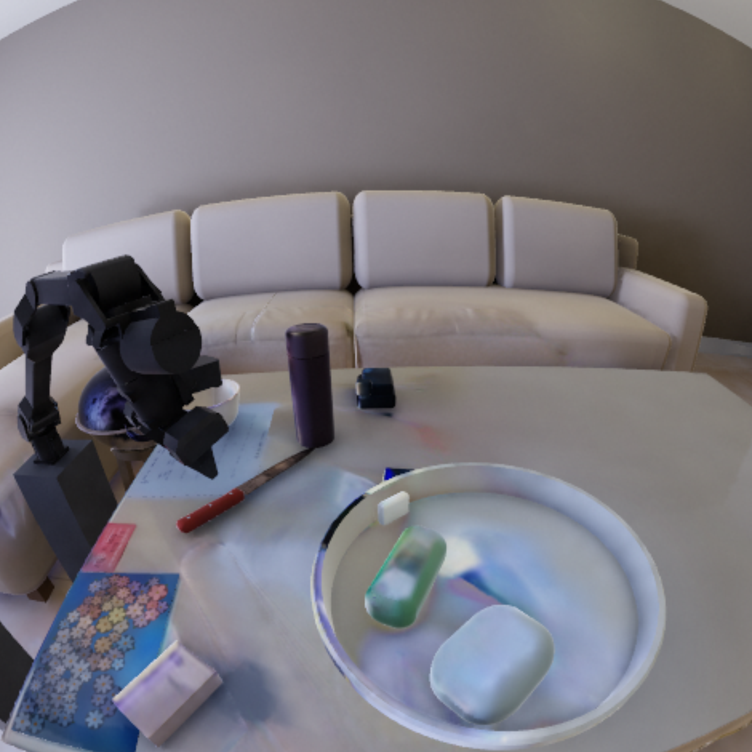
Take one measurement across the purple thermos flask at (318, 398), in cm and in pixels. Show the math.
Actual size ≈ 6.0 cm
Edges: (293, 401), (332, 397)
Size in the image = √((332 - 293)² + (401 - 397)²) = 39 px
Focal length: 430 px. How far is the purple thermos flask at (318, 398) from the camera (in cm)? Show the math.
Distance from the camera = focal length · actual size / size in the image = 430 · 6.0 / 39 = 66.2 cm
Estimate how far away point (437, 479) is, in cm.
47.2
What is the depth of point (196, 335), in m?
0.371
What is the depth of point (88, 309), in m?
0.342
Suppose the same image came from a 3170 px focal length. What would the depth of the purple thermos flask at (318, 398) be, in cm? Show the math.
Distance from the camera = focal length · actual size / size in the image = 3170 · 6.0 / 39 = 487.7 cm
